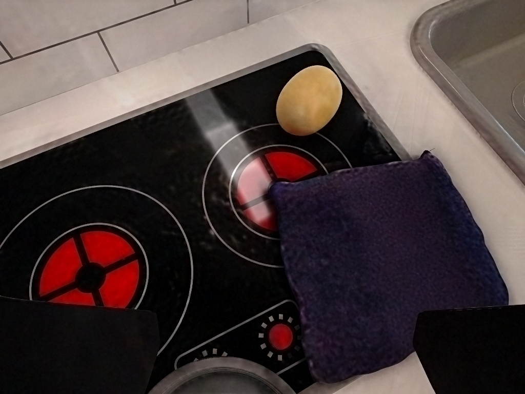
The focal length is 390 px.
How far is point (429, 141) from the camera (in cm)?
24.1
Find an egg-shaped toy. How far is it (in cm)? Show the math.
Position in the image: (302, 92)
Edges: (282, 127), (335, 74)
Size in the image = √((335 - 282)² + (127 - 74)²) = 75 px
Real size ≈ 4.3 cm
Depth = focal length · real size / size in the image = 390 · 4.3 / 75 = 22.4 cm
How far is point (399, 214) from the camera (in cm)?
21.0
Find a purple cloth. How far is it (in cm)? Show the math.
Position in the image: (348, 272)
Edges: (289, 286), (484, 242)
Size in the image = √((484 - 289)² + (286 - 242)²) = 200 px
Real size ≈ 10.5 cm
Depth = focal length · real size / size in the image = 390 · 10.5 / 200 = 20.5 cm
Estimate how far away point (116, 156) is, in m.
0.229
